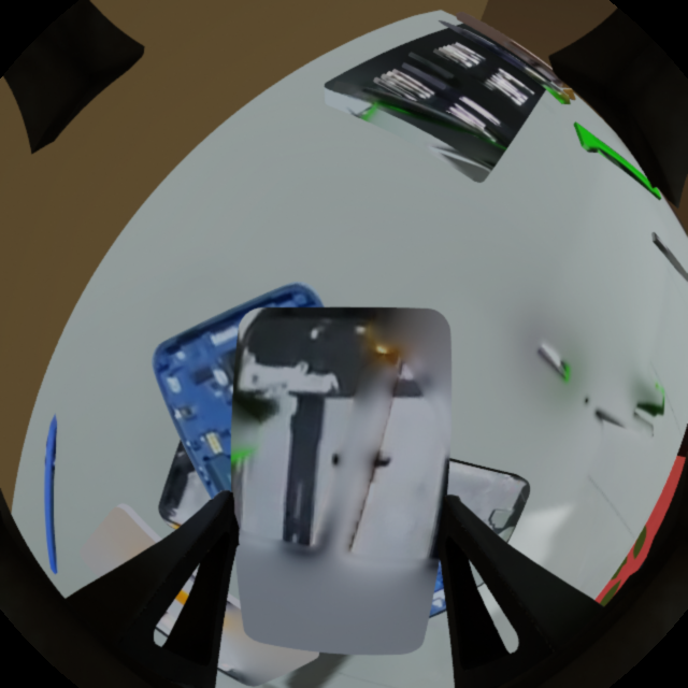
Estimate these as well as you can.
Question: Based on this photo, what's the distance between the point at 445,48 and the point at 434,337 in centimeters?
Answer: 23.0

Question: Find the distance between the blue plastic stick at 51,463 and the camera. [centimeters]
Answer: 11.5

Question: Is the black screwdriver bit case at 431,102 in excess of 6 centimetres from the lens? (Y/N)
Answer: Y.

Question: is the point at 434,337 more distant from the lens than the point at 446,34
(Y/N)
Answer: N.

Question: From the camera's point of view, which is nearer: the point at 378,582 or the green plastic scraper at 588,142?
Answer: point at 378,582

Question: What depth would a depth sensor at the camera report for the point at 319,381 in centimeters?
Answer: 9.3

